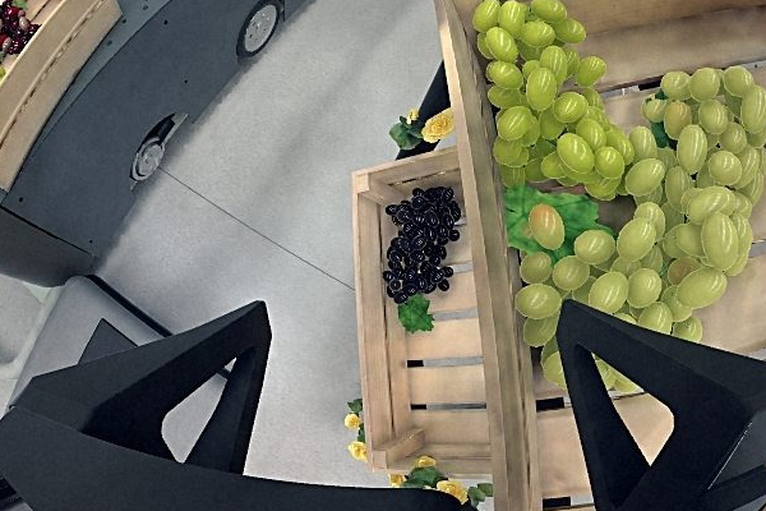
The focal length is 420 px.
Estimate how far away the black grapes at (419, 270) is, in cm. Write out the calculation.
Real size ~ 22.3 cm
Opposite edges: (416, 330), (424, 191)
Size in pixels = sqrt((424 - 416)**2 + (330 - 191)**2) = 139 px
Distance = focal length * real size / size in pixels = 420 * 22.3 / 139 = 67.4 cm
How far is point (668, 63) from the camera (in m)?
0.290
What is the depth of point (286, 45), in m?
1.224
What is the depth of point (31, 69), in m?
0.436
